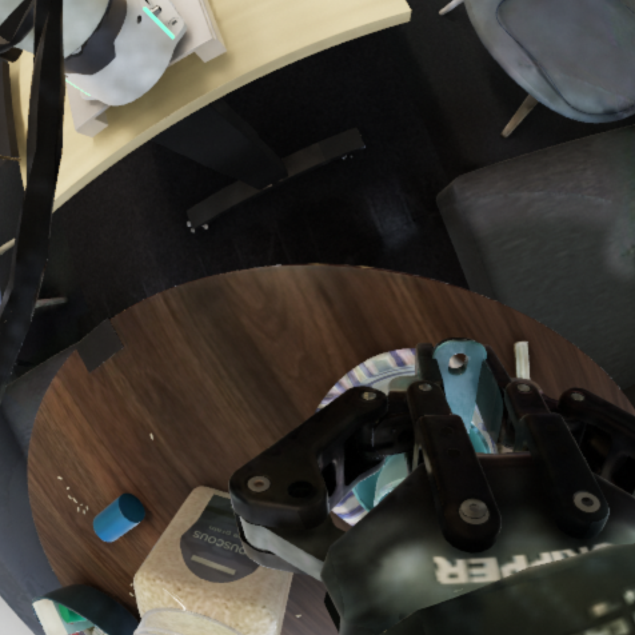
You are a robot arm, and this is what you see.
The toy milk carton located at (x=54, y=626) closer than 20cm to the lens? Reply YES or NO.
NO.
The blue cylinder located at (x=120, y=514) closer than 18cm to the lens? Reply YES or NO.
NO.
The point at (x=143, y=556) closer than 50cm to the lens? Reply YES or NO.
YES.
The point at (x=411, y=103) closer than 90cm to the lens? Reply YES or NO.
NO.
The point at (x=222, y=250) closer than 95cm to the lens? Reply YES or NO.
NO.
